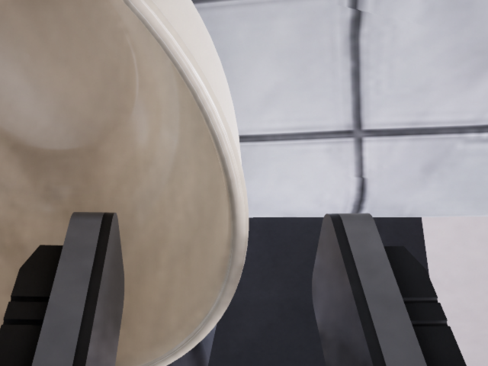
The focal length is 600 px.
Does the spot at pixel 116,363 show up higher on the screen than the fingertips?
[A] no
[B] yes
A

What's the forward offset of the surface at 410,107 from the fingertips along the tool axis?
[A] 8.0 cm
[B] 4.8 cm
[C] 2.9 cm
B

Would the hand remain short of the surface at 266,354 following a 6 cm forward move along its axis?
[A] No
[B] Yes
B

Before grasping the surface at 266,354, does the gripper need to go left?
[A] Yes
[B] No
B

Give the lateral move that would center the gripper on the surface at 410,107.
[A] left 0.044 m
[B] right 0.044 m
B

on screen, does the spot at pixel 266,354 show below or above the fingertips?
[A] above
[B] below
B

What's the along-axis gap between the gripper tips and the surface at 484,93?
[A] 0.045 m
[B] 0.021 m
A

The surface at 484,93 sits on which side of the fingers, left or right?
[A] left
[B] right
B

